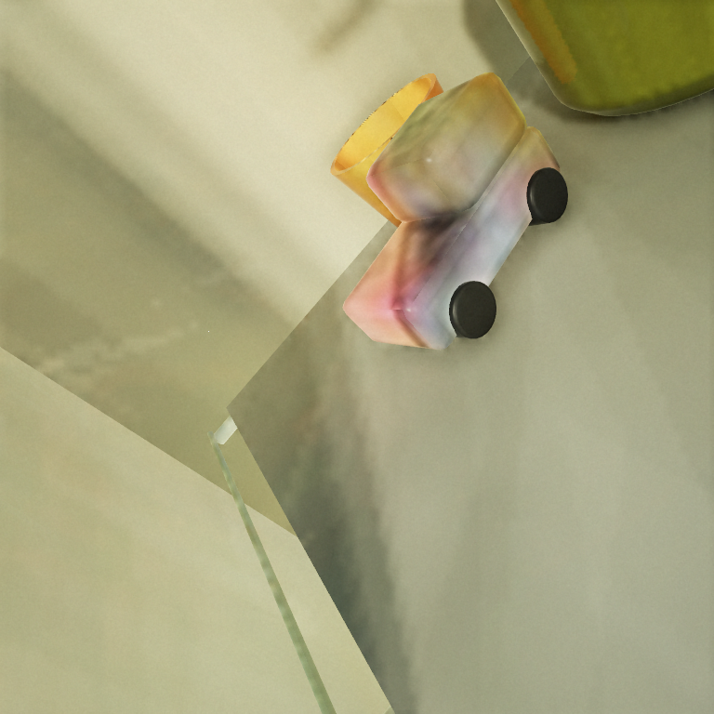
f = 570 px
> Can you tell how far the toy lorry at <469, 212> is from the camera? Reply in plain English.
By my estimate, the toy lorry at <469, 212> is 14 cm from the camera.
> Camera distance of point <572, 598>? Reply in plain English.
In this image, the depth of point <572, 598> is roughly 9 cm.
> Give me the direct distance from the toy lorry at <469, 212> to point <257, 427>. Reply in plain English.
The distance separating the toy lorry at <469, 212> and point <257, 427> is roughly 10 cm.
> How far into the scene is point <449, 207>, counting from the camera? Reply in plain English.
The distance between the lens and point <449, 207> is 14 cm.
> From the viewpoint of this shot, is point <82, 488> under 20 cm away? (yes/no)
yes
